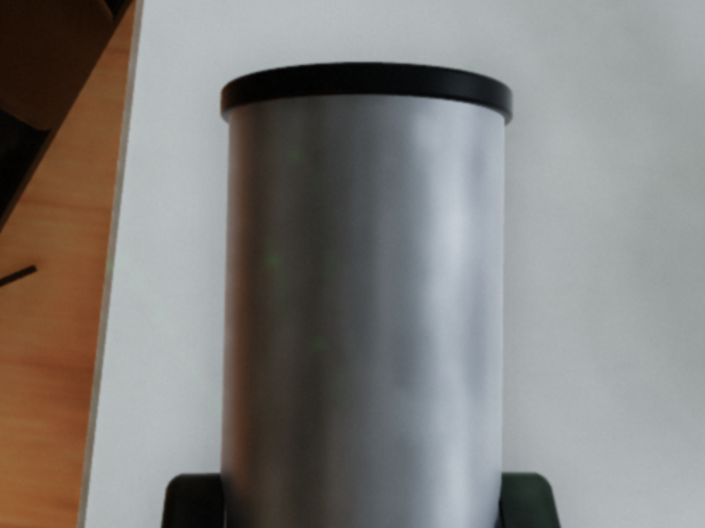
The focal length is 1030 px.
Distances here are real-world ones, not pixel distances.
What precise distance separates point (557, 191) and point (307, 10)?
0.151ft

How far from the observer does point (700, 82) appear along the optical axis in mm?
156

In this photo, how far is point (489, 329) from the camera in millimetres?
109

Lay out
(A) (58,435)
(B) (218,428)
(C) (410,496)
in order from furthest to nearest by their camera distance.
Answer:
1. (A) (58,435)
2. (B) (218,428)
3. (C) (410,496)

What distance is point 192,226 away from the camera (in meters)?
0.151

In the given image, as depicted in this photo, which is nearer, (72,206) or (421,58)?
(421,58)

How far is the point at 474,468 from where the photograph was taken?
10.6cm

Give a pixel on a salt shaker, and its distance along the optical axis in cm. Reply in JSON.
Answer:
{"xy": [360, 397], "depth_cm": 10.2}

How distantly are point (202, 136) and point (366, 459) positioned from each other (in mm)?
67

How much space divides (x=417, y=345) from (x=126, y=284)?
0.062 m

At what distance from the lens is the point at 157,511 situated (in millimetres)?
150

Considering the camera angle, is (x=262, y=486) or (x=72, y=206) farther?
(x=72, y=206)

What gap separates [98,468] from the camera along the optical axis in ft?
0.489

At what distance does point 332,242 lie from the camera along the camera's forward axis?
0.337 ft

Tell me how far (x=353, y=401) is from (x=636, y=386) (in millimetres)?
67

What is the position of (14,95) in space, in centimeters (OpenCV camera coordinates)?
(-21.1, -10.6, 63.2)

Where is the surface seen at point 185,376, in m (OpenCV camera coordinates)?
(-0.024, 0.016, 0.150)

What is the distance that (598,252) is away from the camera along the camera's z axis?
15.5 centimetres
